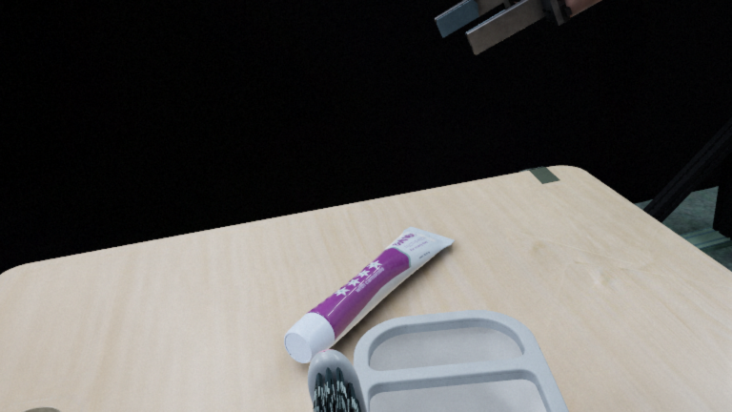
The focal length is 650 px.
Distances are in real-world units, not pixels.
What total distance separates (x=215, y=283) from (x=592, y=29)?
1.44 meters

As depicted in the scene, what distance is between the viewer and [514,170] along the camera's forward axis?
1.77 metres

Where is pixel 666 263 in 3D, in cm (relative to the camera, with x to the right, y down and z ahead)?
(24.0, 4.6, 51.8)

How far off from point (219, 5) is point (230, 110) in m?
0.24

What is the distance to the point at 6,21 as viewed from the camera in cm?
138.6

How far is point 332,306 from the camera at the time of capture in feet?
1.48

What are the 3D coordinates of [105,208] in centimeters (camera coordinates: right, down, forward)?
(-62.5, 0.6, 155.5)

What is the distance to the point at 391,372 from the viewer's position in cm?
26.5

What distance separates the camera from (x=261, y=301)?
527 mm

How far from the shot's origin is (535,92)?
1724 millimetres

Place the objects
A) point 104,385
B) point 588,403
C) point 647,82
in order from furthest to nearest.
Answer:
point 647,82 → point 104,385 → point 588,403

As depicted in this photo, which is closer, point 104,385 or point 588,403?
point 588,403

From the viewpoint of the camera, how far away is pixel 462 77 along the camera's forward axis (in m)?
1.66

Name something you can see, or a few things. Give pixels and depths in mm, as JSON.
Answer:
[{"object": "toothbrush", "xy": [338, 377], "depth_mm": 160}]

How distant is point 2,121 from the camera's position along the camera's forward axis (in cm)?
146.2

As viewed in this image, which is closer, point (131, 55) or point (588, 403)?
point (588, 403)

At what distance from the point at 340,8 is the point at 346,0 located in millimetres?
22

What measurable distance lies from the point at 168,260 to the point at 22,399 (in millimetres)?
186
